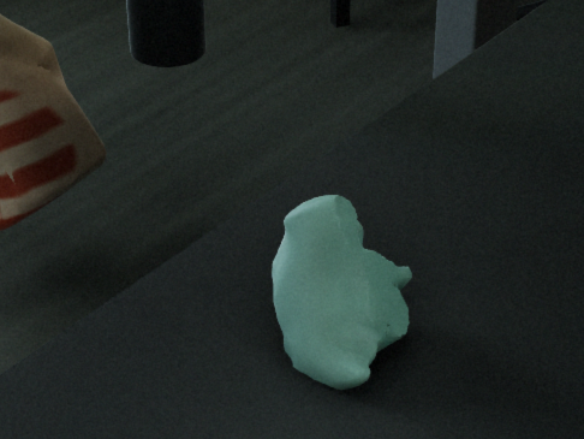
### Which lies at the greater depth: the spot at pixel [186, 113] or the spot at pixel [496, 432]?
the spot at pixel [186, 113]

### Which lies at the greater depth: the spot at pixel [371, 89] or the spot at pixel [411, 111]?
the spot at pixel [371, 89]

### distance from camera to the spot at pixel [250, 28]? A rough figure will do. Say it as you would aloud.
two hundred twenty-seven centimetres

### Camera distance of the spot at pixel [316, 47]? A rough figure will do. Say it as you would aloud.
two hundred twenty-one centimetres

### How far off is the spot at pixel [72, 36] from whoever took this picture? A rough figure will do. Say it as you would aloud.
two hundred twenty-four centimetres

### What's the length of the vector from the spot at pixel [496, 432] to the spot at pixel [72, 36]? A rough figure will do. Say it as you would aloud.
one hundred ninety-eight centimetres

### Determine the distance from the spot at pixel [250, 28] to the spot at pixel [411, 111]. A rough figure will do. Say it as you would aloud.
one hundred eighty-two centimetres

